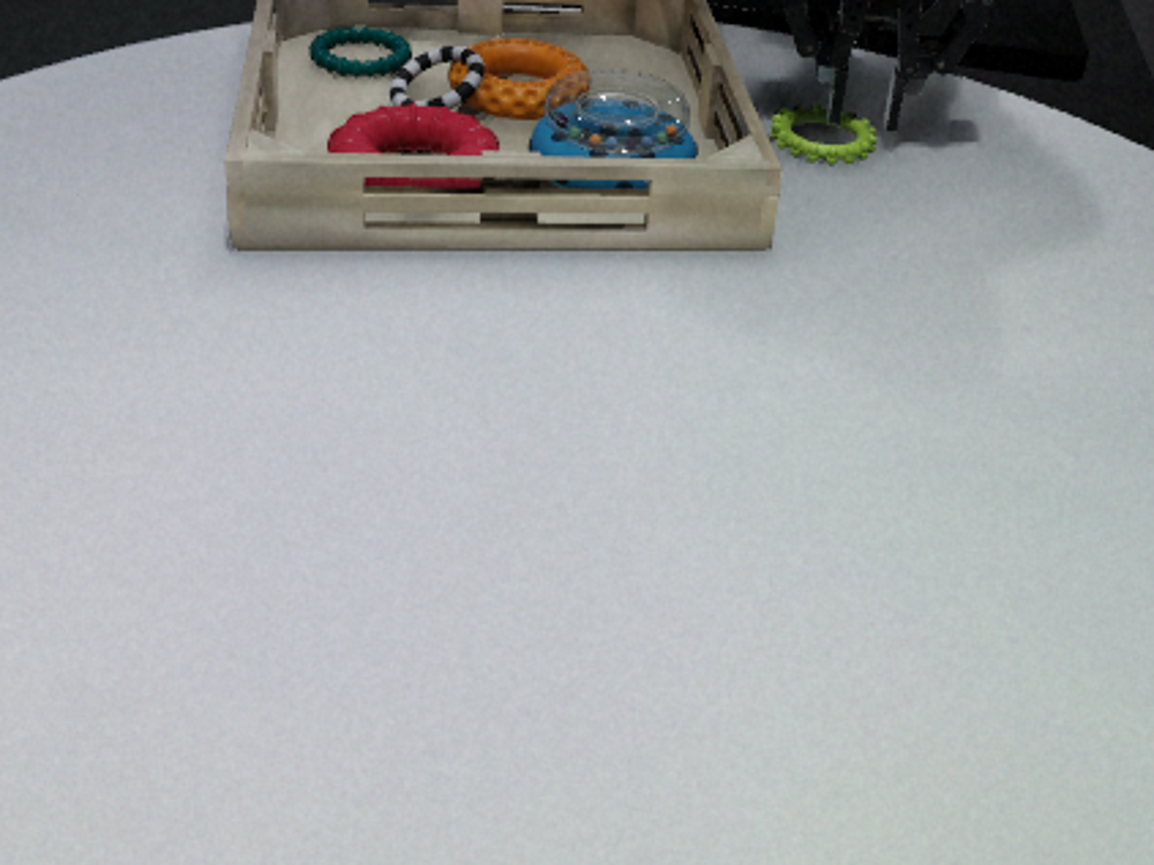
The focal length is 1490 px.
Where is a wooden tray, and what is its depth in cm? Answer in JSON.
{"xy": [287, 151], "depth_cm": 74.2}
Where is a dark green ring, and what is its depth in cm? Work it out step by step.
Pixel: (317, 45)
Edge pixels: (308, 53), (411, 53)
Apparent size = 411 - 308 = 103 px
Real size ~ 6.4 cm
Distance = focal length * real size / apparent size = 1490 * 6.4 / 103 = 92.6 cm
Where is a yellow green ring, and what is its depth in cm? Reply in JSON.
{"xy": [784, 121], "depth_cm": 94.2}
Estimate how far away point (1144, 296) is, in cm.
83.1
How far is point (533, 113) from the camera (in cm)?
90.9
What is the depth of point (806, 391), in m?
0.714
